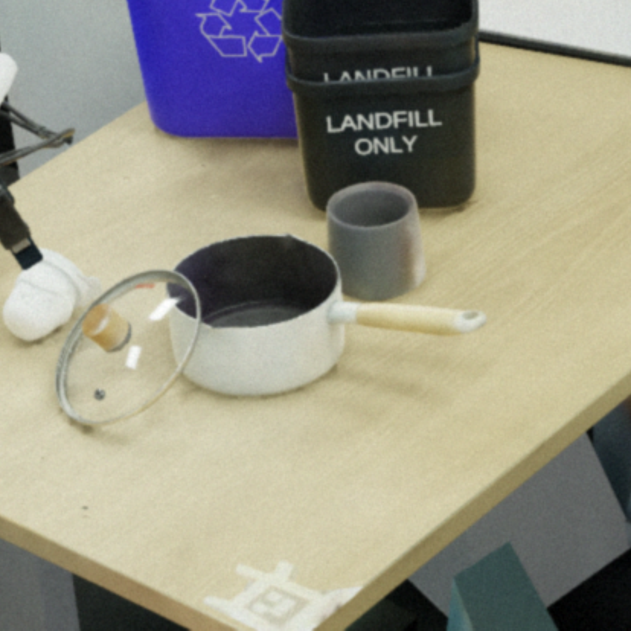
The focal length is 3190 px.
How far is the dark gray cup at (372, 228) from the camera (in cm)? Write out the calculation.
Real size: about 11.9 cm
Edge pixels: (366, 183), (382, 299)
Size in the image = sqrt((382 - 366)^2 + (299 - 183)^2) = 117 px
Depth = focal length * real size / size in the image = 3190 * 11.9 / 117 = 324.5 cm
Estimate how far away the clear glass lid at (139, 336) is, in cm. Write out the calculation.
Real size: about 16.8 cm
Edge pixels: (64, 412), (191, 285)
Size in the image = sqrt((191 - 64)^2 + (412 - 285)^2) = 180 px
Depth = focal length * real size / size in the image = 3190 * 16.8 / 180 = 297.7 cm
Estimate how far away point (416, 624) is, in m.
3.783
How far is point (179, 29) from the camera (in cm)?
329.6
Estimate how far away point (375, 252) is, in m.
3.039
